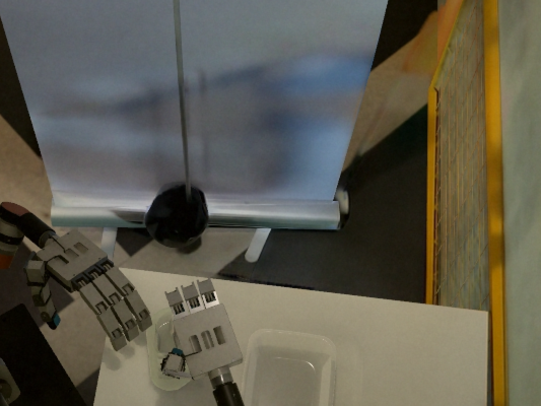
Out of the spot at pixel (175,343) and the spot at pixel (44,384), the one further from the camera is the spot at pixel (44,384).
The spot at pixel (6,266) appears at a camera distance of 7.4 ft.
The distance from the camera to the spot at pixel (89,245) is 7.0 ft.
From the spot at pixel (39,360) to the spot at pixel (89,245) it is 1.8 ft.
As far as I can tell, the spot at pixel (39,360) is 8.4 ft from the camera.
Straight-line distance, the spot at pixel (44,384) to the spot at pixel (13,320): 0.6 ft.
